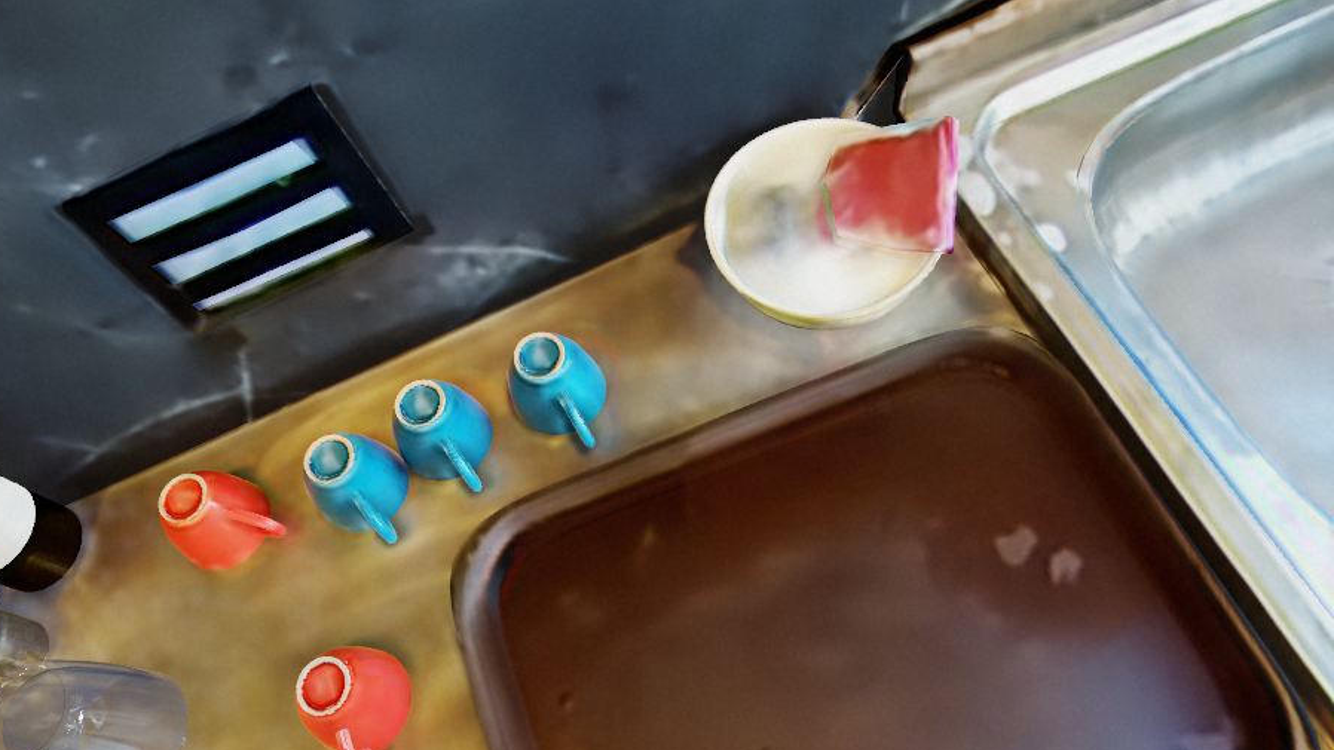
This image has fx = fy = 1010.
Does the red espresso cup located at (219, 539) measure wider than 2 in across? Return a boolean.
true

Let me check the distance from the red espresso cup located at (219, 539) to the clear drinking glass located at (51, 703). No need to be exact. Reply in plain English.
The Euclidean distance from the red espresso cup located at (219, 539) to the clear drinking glass located at (51, 703) measures 5 in.

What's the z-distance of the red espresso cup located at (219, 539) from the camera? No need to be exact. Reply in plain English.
As far as I can tell, the red espresso cup located at (219, 539) is 26 in from the camera.

